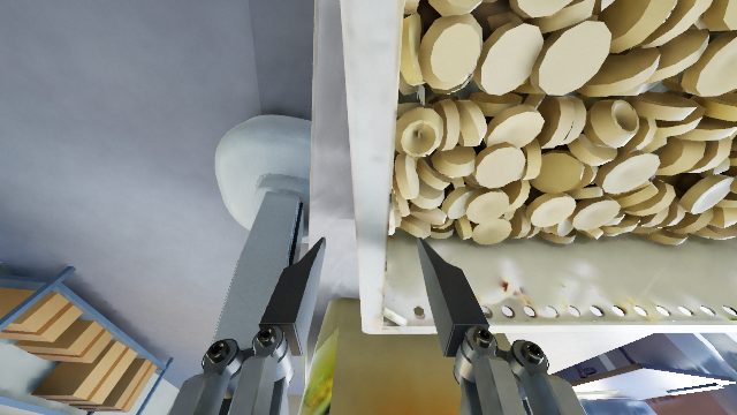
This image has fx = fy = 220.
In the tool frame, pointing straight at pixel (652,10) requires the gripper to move up.
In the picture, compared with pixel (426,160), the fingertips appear lower.
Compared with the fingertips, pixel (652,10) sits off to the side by 15.3 centimeters right.
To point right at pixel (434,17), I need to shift 3.8 centimeters right and 12.0 centimeters up.
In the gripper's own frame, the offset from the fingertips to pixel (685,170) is 25.7 centimeters right, 2.4 centimeters up and 6.3 centimeters forward.
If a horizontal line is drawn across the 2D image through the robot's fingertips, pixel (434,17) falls above it.
